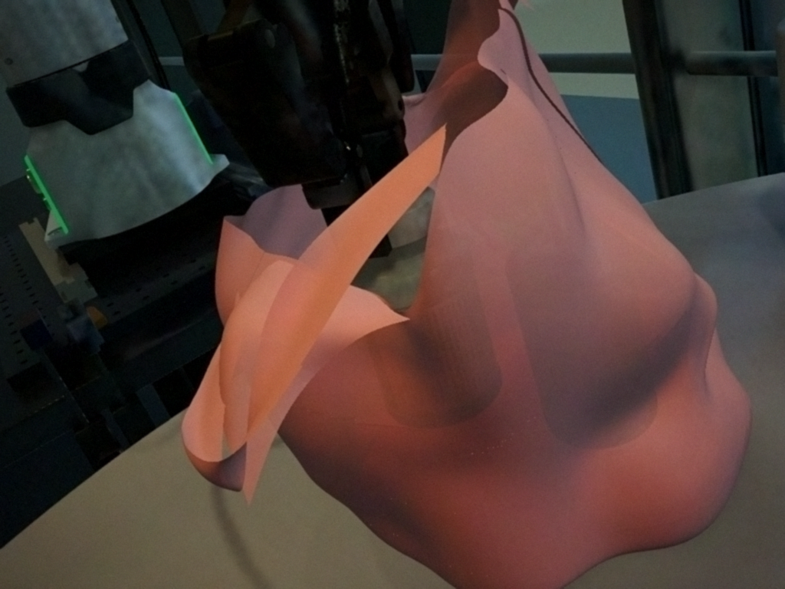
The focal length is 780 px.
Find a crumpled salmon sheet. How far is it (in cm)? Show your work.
Pixel: (454, 412)
Endpoints: (243, 491), (649, 217)
Span in the image = √((649 - 243)² + (491 - 217)²) = 490 px
True span ≈ 14.5 cm
Depth = focal length · true span / span in the image = 780 · 14.5 / 490 = 23.1 cm
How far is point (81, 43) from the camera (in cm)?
63.5
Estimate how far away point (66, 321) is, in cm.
52.3
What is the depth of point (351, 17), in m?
0.290
